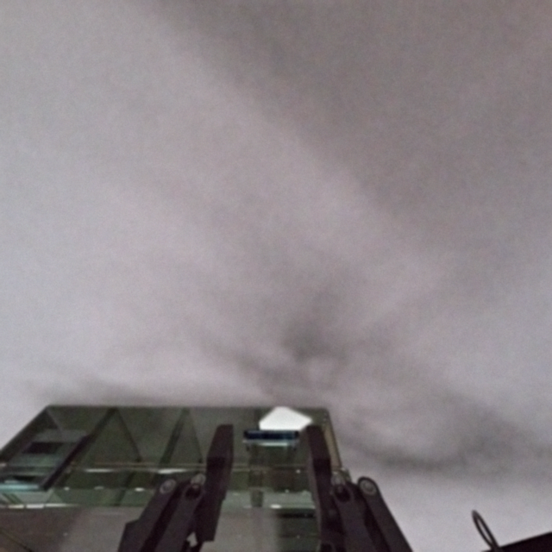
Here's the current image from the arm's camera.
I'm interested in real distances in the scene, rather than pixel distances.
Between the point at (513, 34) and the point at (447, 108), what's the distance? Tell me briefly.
Somewhere around 2.3 cm.

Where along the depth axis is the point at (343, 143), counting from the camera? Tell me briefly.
Close to 7.6 cm.

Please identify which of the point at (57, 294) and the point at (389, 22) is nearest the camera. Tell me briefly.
The point at (389, 22) is closer to the camera.

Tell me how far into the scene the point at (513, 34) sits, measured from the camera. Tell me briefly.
6.4 cm from the camera.

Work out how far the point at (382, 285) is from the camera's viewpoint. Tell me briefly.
The point at (382, 285) sits about 10.1 cm away.

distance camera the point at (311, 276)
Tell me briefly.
Roughly 9.9 cm.

